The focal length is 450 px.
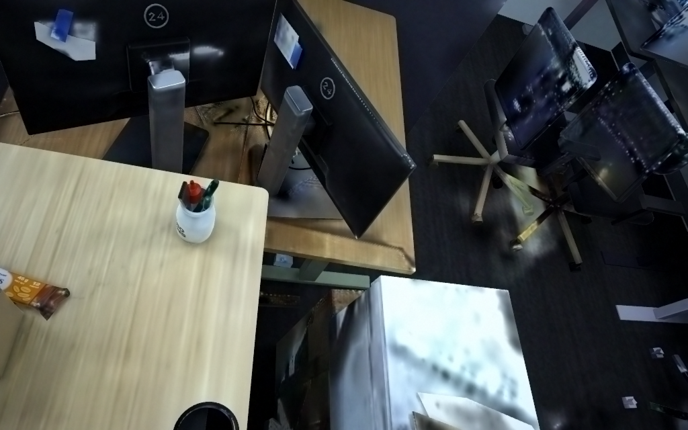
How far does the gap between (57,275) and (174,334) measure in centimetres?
20.2

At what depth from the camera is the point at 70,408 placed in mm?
635

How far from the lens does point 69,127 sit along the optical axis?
988 mm

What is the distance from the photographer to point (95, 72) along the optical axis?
34.58 inches

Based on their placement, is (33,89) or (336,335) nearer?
(33,89)

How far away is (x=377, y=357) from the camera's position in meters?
0.898

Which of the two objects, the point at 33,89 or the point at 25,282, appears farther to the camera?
the point at 33,89

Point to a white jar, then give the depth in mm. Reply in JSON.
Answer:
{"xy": [190, 231], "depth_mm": 760}

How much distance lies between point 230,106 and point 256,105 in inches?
3.21

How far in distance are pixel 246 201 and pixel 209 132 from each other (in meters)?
0.504

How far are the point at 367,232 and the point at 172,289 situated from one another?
633 millimetres

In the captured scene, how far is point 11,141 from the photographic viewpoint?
3.582 ft

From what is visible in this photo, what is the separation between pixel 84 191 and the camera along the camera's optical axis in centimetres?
78.4

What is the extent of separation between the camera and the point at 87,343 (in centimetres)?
67.8

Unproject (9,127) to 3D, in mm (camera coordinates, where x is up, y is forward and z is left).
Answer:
(212, 1106, 816)

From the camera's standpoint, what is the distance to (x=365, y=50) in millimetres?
1646

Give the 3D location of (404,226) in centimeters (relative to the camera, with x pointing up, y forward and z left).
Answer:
(-3.4, 132.9, -17.6)

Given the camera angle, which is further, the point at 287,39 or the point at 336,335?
the point at 336,335

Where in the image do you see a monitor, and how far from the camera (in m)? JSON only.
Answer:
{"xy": [318, 110], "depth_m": 1.006}

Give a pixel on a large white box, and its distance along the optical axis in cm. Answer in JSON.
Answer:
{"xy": [474, 356], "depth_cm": 94.6}
